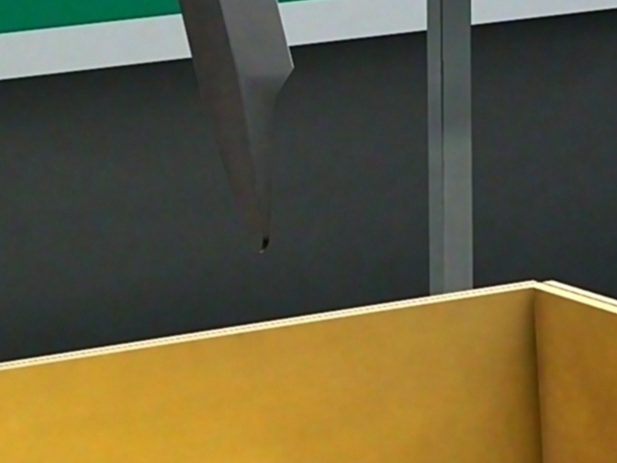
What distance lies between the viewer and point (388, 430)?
0.804 m

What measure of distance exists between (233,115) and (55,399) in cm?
15.3

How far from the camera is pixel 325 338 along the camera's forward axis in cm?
79.4

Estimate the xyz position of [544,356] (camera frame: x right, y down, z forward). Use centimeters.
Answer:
(6.1, 3.2, 81.5)

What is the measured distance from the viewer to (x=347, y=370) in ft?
2.616

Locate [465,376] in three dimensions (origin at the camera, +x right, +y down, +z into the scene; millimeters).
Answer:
(41, 37, 811)

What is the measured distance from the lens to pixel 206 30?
2.104 feet

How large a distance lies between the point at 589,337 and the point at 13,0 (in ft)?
4.850

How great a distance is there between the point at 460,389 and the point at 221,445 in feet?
0.220

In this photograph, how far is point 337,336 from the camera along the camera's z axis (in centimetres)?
79.5

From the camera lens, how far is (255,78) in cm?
63.3

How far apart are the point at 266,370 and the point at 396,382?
0.036 m

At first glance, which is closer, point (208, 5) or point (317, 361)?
point (208, 5)

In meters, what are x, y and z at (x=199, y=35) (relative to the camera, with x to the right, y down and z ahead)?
(-0.022, -0.040, 0.645)

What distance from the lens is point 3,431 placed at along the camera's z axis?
762mm

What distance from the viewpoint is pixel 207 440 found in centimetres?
78.4

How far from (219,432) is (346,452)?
3.6 cm

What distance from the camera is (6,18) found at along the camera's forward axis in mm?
2231
